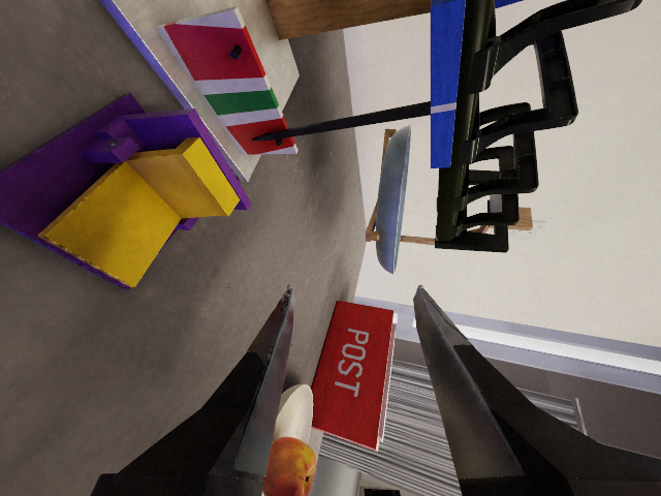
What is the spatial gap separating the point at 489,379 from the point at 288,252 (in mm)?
282

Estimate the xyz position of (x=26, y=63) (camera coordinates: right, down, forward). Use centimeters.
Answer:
(-12.7, -7.7, 10.0)

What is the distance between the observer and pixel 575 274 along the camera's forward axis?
84.2 cm

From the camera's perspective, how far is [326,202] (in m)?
0.466

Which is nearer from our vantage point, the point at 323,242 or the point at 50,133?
the point at 50,133

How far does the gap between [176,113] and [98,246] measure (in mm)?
69

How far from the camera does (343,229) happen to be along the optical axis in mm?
604

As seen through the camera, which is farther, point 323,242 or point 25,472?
point 323,242

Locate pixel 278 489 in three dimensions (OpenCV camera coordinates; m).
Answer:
(-0.064, 0.294, 0.292)

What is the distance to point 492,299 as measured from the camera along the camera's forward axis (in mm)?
1119

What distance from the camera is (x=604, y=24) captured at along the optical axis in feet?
1.228

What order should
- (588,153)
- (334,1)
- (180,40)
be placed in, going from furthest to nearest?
(588,153), (334,1), (180,40)

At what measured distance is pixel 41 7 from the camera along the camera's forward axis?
10.2 centimetres

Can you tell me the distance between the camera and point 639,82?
16.37 inches

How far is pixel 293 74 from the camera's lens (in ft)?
0.923

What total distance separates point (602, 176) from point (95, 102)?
0.872 metres

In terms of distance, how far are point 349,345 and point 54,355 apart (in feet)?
1.567
